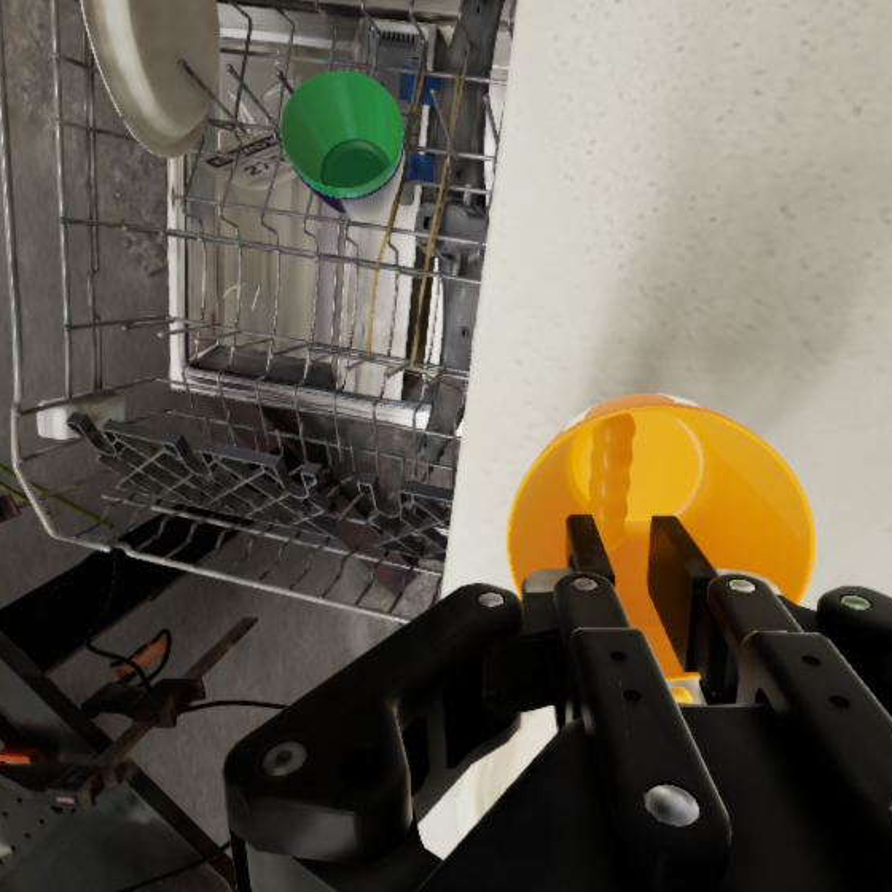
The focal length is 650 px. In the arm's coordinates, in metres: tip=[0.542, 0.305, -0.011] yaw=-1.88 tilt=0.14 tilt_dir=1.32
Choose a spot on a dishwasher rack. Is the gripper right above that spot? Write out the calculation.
Dishwasher rack: at (453, 207)
Going straight down, the gripper lands at: (614, 496)
Gap right in the picture ≈ -0.120 m
Gap up in the picture ≈ 0.113 m
Picture right, in the arm's axes = (cos(yaw), sin(yaw)) = (cos(-1.88), sin(-1.88)) = (-0.304, -0.953)
Picture up, in the arm's axes = (-sin(yaw), cos(yaw)) = (0.953, -0.304)
Move = gap right × picture right + gap up × picture up = -0.120 × (-0.304, -0.953) + 0.113 × (0.953, -0.304) = (0.144, 0.080) m
Goal = tip + move = (0.542, 0.305) + (0.144, 0.080) = (0.686, 0.385) m
Length of the move = √(0.144² + 0.080²) = 0.165 m
Lined up (within 0.02 m)? 0.165 ≥ 0.02, so no
